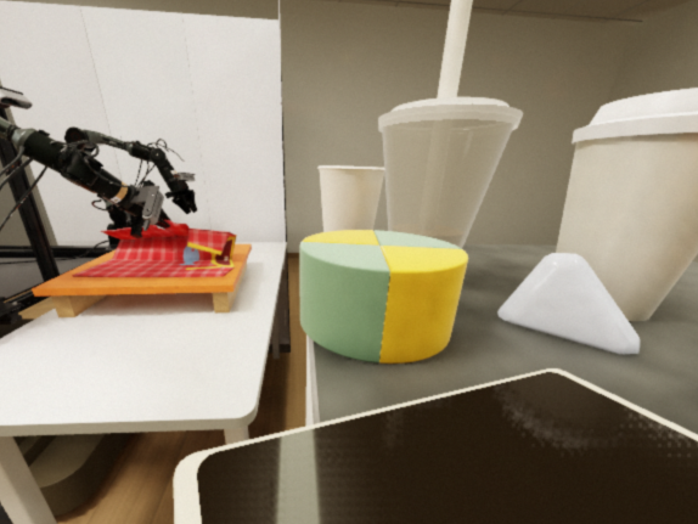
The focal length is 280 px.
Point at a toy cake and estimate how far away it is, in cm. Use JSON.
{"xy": [339, 315], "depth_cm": 12.5}
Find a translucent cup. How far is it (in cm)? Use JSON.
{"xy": [456, 156], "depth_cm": 16.5}
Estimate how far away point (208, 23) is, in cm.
121.7
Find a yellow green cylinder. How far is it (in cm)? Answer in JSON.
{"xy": [429, 302], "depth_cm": 11.8}
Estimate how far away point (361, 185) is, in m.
0.219
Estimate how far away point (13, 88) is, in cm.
124.8
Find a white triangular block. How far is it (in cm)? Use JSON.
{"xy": [580, 309], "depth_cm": 14.6}
